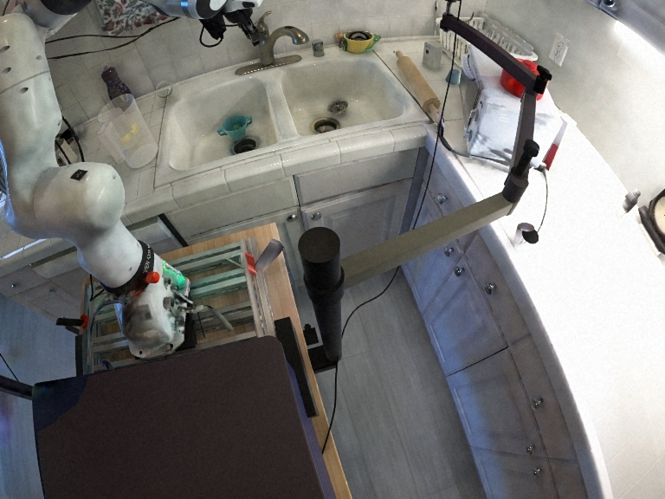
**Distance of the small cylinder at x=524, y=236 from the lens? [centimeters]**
63.5

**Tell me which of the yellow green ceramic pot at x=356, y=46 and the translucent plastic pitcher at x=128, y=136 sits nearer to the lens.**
translucent plastic pitcher

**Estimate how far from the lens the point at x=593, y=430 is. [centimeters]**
45.0

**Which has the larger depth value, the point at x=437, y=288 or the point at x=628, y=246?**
point at x=437, y=288

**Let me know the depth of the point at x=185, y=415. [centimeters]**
39.1

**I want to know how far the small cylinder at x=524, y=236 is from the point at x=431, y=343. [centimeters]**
96.2

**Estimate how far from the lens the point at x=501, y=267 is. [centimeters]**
68.7

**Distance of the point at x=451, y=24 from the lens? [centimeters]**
49.6

